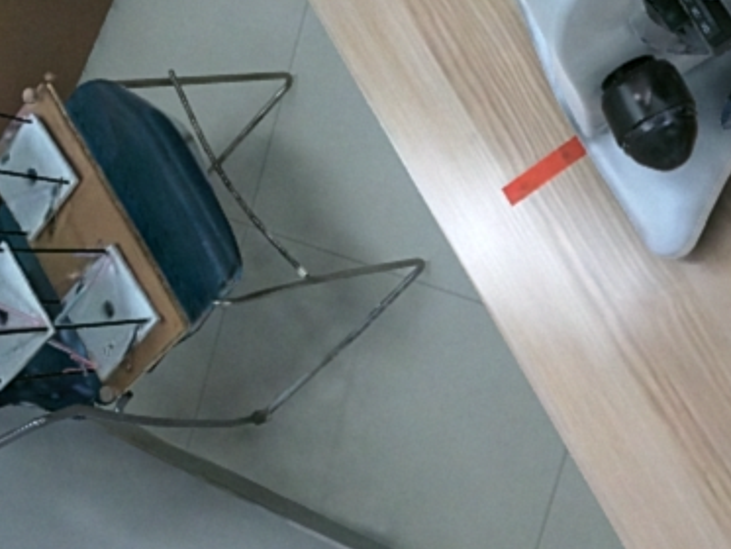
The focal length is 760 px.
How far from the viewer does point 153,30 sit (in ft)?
6.062

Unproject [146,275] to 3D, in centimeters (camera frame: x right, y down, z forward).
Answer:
(-31.5, 0.2, 120.4)

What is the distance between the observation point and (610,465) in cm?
56.2

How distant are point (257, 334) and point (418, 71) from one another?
1063mm

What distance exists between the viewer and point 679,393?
0.538 meters

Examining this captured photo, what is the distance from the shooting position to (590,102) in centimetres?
47.1

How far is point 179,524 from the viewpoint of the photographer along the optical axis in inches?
55.60

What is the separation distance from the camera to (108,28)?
6.301 feet

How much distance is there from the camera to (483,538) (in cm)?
136.5

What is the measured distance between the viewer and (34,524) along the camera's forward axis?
1313 mm

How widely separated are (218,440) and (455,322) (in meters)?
0.609

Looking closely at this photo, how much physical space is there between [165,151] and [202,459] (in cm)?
72.6

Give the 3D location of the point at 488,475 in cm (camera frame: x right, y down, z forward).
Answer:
(23.1, 37.0, 136.6)

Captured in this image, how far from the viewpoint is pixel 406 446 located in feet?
4.780

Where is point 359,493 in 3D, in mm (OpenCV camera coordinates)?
(-3, 430, 1505)
